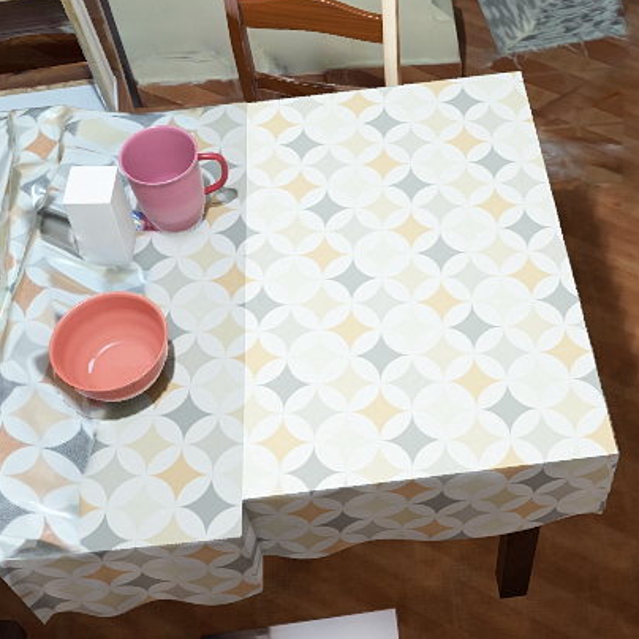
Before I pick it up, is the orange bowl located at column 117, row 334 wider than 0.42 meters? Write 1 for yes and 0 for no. 0
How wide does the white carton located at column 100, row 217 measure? 0.10 meters
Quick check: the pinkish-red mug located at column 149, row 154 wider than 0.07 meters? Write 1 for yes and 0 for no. 1
